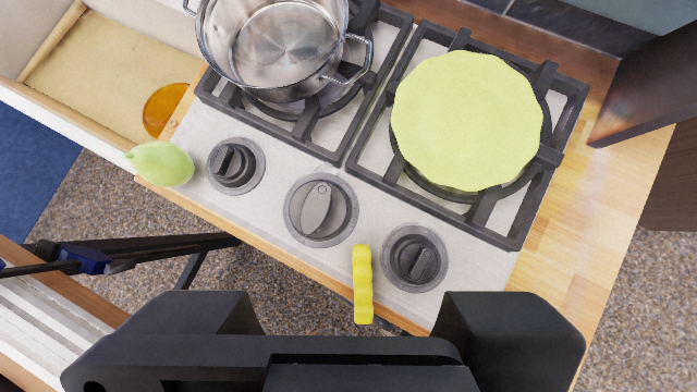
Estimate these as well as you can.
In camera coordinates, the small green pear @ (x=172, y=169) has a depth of 160 millimetres.
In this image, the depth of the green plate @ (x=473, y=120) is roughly 155 millimetres.
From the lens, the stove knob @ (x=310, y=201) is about 156 millimetres away.
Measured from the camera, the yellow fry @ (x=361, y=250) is 160 millimetres away.
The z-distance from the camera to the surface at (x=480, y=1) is 197 millimetres.
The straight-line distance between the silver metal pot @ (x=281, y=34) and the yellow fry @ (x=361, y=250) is 173 millimetres.
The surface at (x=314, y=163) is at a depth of 182 millimetres.
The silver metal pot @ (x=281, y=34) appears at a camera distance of 174 millimetres.
